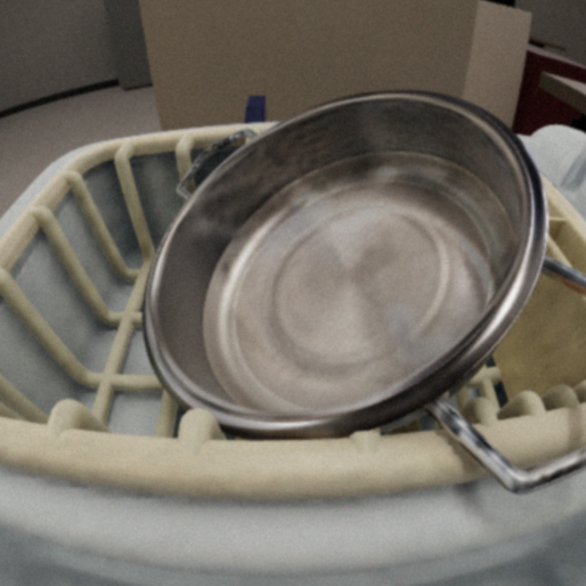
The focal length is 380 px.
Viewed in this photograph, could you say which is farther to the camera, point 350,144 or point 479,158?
point 350,144

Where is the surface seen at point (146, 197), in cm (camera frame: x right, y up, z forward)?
(-6.6, 4.3, 15.6)

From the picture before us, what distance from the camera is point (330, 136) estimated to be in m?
0.115

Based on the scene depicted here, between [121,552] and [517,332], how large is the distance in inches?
4.26

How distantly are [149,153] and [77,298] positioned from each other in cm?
6.5

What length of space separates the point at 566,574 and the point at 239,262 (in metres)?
0.145

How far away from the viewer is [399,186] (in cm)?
11.3

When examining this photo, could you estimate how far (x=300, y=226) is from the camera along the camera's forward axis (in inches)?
4.89

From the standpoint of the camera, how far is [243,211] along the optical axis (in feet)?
0.412

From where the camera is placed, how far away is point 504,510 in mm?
46

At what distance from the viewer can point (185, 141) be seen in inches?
5.09

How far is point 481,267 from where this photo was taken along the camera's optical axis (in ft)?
0.279

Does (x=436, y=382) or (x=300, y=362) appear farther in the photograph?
(x=300, y=362)

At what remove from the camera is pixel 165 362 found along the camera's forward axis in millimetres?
77

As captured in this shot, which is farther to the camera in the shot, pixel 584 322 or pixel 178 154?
pixel 178 154

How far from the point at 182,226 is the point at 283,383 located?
5.5cm

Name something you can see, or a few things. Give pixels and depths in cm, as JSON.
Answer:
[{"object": "silver metal pot", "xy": [441, 222], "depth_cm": 9.8}, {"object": "yellow dish rack", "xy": [350, 460], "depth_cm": 4.9}]

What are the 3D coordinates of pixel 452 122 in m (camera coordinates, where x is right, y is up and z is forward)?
(0.041, 0.044, 0.084)
